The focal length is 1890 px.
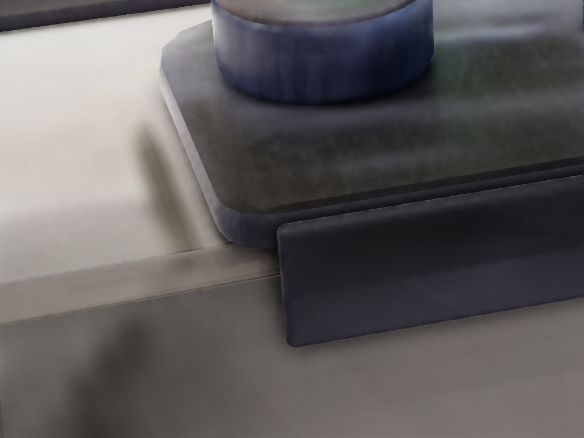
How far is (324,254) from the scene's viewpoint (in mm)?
447

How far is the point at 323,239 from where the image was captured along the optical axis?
44.5 centimetres

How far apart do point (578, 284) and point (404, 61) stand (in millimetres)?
78

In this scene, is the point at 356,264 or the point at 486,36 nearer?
the point at 356,264

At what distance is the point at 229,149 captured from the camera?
0.478 meters

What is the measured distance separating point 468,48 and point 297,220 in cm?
10.5

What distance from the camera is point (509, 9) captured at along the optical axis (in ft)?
1.804

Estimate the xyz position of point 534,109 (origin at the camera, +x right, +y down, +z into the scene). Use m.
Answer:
(0.062, -0.028, 0.486)

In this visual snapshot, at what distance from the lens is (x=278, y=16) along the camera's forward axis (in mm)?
492

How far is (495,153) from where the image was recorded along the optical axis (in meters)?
0.464

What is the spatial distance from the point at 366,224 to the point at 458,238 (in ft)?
0.077

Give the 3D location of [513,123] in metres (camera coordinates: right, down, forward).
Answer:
(0.056, -0.024, 0.479)

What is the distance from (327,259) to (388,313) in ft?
0.074

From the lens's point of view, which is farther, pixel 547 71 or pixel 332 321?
pixel 547 71

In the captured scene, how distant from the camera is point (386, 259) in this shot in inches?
17.76

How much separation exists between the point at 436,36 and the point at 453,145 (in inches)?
2.89

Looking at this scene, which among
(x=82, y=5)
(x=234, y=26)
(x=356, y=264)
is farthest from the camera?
(x=82, y=5)

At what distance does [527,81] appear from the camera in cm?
50.2

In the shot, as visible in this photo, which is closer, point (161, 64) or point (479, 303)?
point (479, 303)

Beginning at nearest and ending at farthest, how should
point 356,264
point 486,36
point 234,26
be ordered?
point 356,264 → point 234,26 → point 486,36

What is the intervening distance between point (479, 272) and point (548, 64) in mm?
80

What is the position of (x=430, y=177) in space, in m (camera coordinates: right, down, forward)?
(0.033, -0.010, 0.455)

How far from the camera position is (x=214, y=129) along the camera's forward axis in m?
0.489
